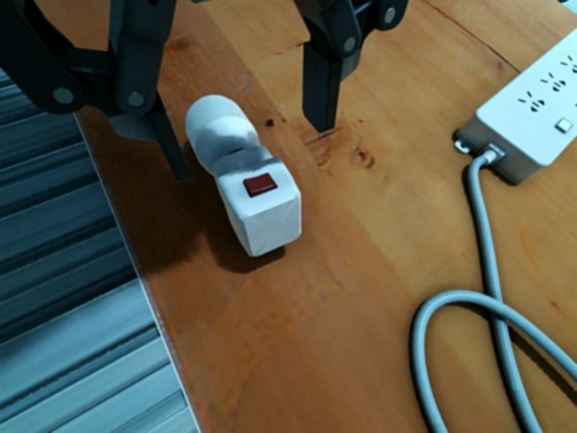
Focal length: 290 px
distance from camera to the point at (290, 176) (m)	0.166
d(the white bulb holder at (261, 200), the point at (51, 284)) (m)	0.165
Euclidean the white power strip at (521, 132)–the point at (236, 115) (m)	0.238
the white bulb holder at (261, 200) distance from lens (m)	0.155
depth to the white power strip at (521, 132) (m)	0.247
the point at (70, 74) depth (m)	0.083
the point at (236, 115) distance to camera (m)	0.205
